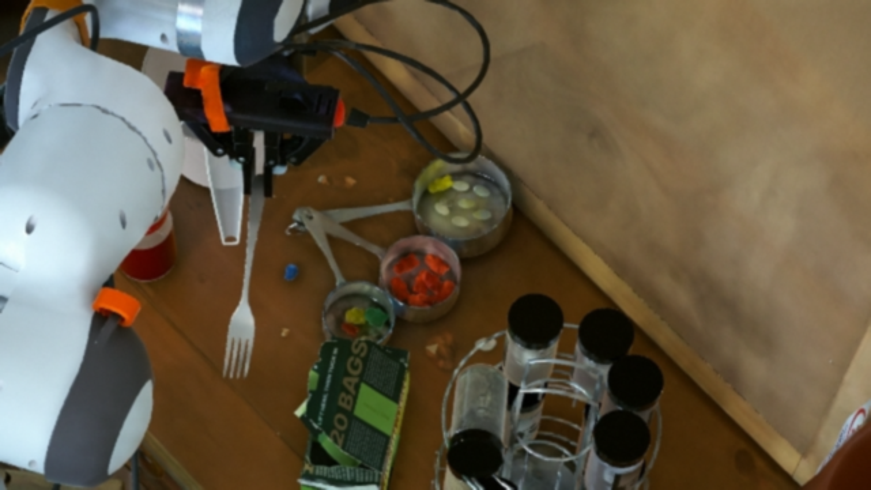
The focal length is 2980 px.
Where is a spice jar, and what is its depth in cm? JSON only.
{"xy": [485, 385], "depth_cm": 238.2}
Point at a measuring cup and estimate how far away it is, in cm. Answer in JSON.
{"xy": [482, 170], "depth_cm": 266.6}
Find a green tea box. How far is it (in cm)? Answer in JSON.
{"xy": [347, 373], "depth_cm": 245.4}
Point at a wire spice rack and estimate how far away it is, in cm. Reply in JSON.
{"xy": [531, 466], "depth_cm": 255.1}
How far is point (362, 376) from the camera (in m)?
2.464
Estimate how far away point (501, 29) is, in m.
2.485
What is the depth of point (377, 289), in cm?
259.6
